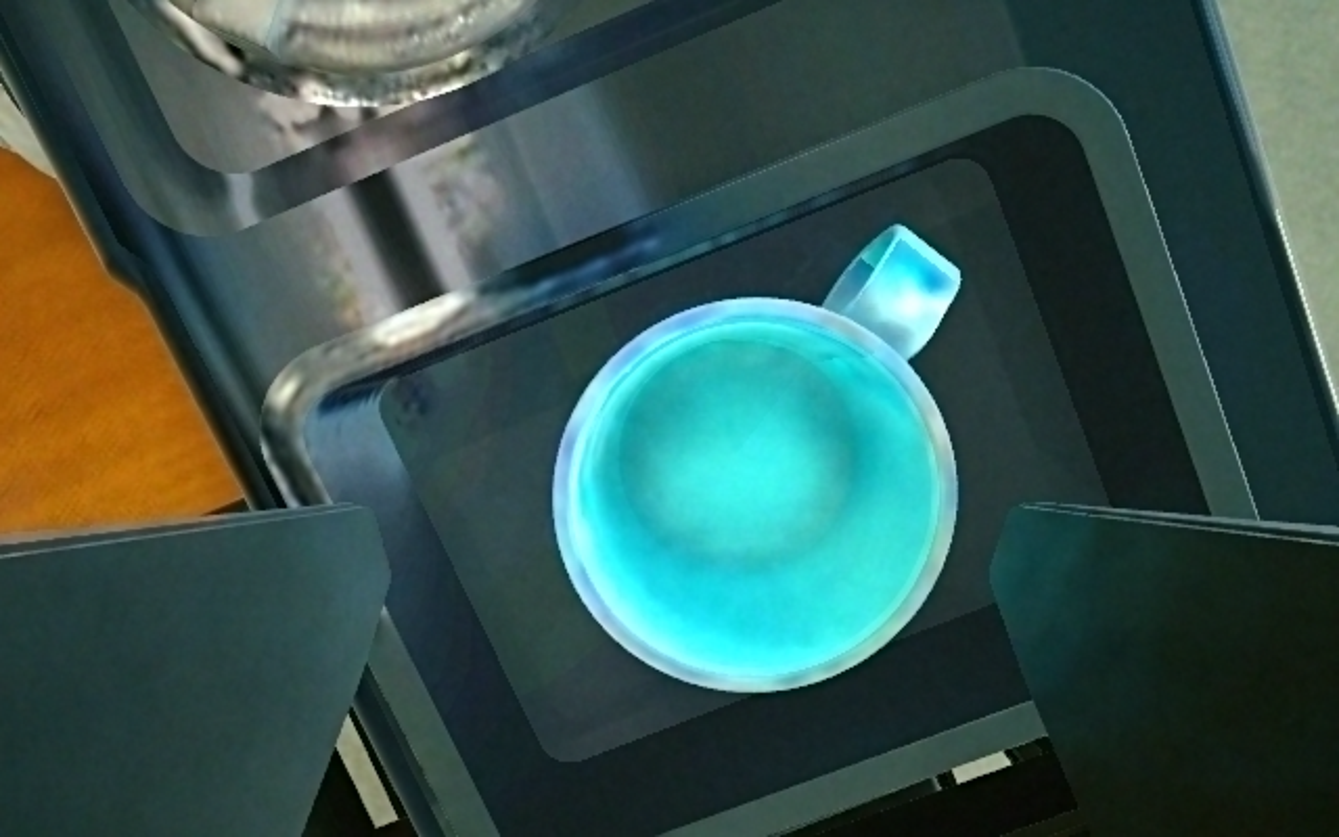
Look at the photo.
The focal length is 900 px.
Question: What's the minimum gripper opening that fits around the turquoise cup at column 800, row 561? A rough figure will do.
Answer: 6 centimetres or so.

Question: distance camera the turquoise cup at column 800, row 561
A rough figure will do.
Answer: Depth: 17 centimetres.

